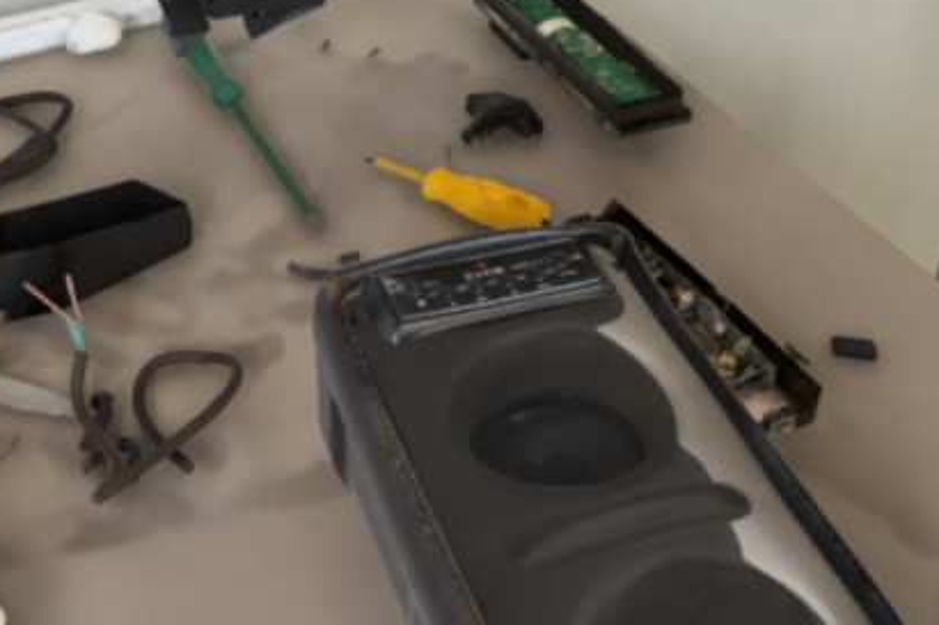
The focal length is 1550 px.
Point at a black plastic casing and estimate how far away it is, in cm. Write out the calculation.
Location: (120, 234)
Edges: (65, 197), (89, 297)
Size in the image = √((89 - 65)² + (297 - 197)²) = 103 px
Real size ≈ 5.5 cm
Depth = focal length × real size / size in the image = 1550 × 5.5 / 103 = 82.8 cm
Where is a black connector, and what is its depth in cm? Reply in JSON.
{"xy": [479, 108], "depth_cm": 94.1}
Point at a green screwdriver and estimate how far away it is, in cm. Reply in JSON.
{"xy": [225, 99], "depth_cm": 93.0}
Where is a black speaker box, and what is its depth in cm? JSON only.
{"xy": [500, 259], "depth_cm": 63.2}
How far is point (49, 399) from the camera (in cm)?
72.1
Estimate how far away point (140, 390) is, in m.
0.730
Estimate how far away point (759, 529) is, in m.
0.531
